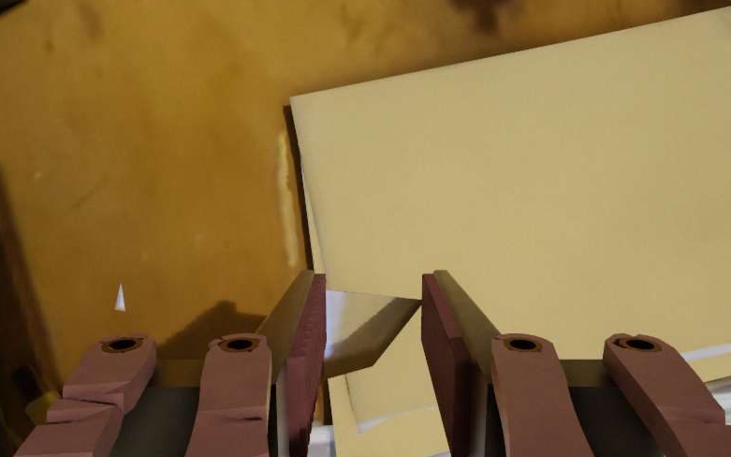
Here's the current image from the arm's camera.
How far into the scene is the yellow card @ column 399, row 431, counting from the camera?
Looks like 10.1 inches.
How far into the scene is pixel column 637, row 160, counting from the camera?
Looks like 9.9 inches.
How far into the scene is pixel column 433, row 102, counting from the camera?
Looks like 9.6 inches.
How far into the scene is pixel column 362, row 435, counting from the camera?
Looks like 10.0 inches.
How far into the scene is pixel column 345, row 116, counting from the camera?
Looks like 9.6 inches.
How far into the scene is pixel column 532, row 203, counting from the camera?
Looks like 9.9 inches.
